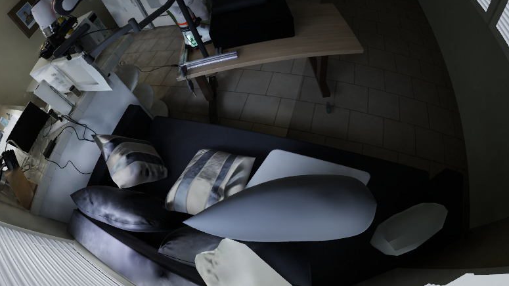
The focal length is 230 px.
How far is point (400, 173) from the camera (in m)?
1.11
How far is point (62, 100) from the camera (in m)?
1.06
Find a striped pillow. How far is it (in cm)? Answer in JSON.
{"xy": [129, 153], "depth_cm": 112.2}
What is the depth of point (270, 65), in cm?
217.1
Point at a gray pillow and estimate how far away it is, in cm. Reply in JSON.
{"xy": [330, 201], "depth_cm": 57.1}
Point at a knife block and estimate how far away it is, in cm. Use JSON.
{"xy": [24, 185], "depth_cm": 88.0}
